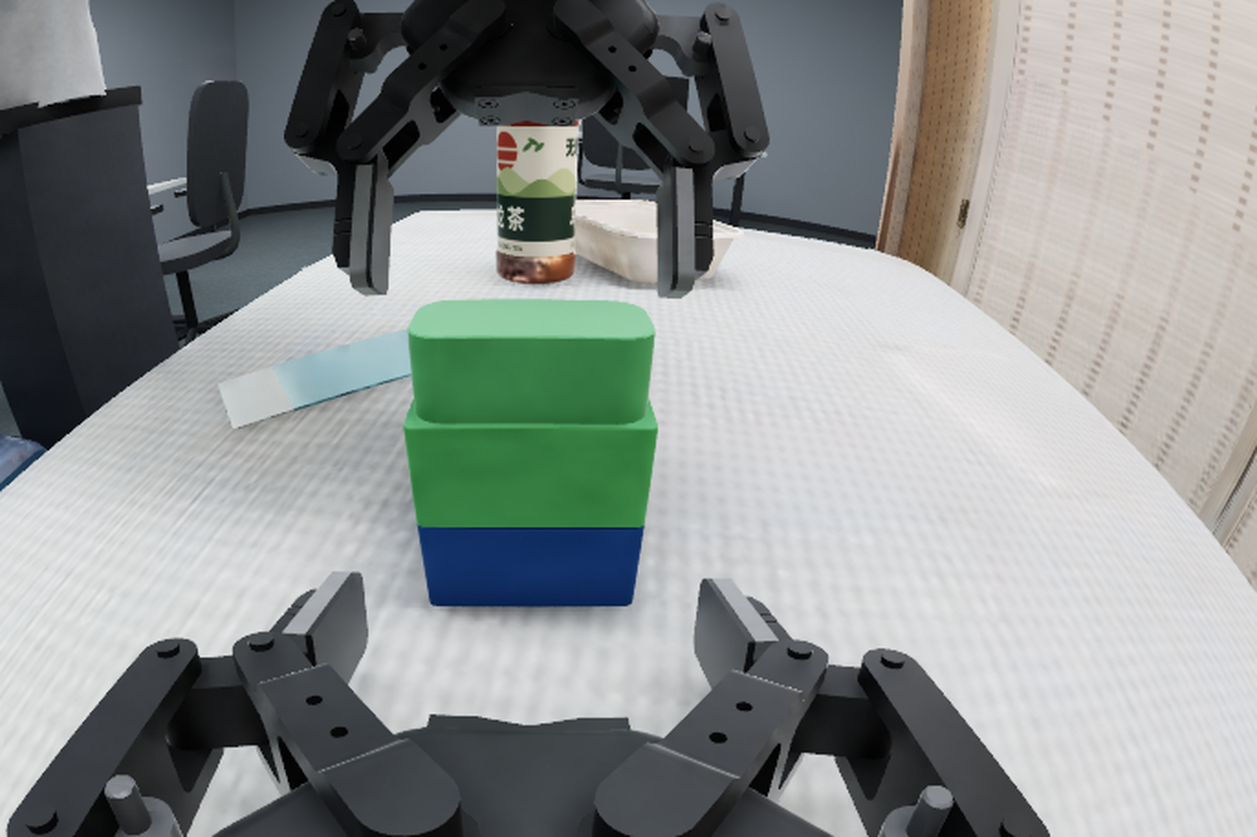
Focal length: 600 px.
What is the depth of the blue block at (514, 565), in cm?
17.4
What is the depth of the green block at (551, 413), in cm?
15.2
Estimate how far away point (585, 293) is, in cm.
43.8
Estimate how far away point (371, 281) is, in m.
0.156
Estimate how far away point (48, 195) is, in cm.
29.9
